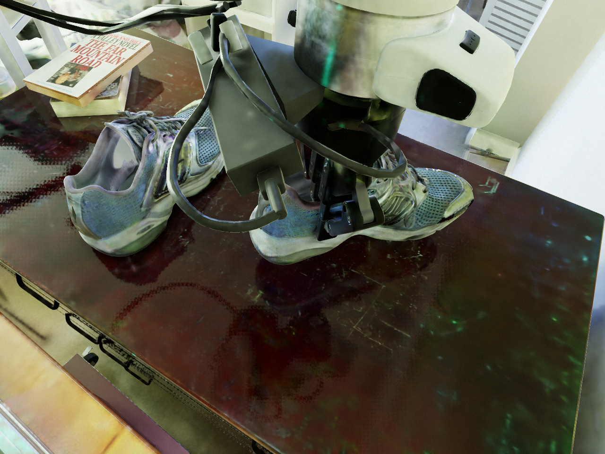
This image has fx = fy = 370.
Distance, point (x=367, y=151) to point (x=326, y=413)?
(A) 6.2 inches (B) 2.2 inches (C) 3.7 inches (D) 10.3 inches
(D)
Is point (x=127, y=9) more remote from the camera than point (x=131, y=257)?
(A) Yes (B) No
(A)
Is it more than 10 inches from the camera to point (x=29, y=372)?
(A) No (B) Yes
(B)
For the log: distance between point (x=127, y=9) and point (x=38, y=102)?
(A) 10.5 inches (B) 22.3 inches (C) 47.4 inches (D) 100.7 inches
(C)
